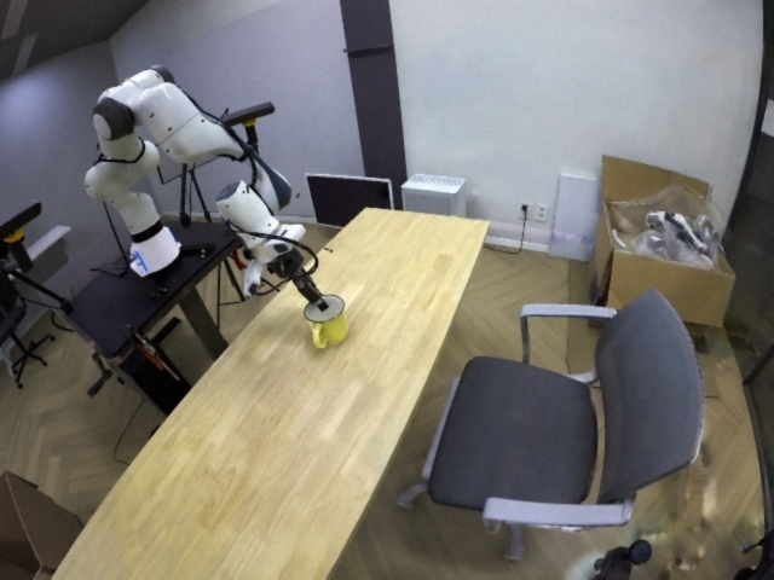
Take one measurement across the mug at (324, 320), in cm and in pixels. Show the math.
Actual span ≈ 8.1 cm
Edges: (310, 325), (344, 314)
Span in the image = √((344 - 310)² + (325 - 314)²) = 36 px
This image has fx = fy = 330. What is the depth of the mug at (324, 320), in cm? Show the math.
Distance from the camera = focal length × actual span / span in the image = 330 × 8.1 / 36 = 74.2 cm
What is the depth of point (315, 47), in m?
1.825
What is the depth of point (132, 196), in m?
0.755
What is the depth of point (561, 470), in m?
0.668
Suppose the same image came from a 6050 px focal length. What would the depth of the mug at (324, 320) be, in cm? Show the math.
Distance from the camera = focal length × actual span / span in the image = 6050 × 8.1 / 36 = 1361.2 cm
